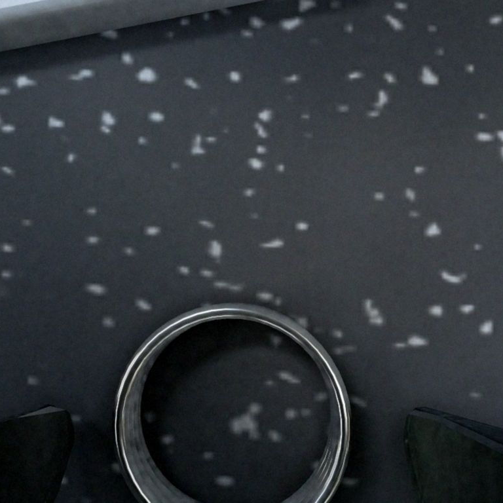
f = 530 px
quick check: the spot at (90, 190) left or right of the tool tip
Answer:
Left.
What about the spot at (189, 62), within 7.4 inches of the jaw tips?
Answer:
Yes.
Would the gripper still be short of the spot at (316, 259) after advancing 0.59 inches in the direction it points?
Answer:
Yes.
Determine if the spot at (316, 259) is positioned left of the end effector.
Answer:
No.
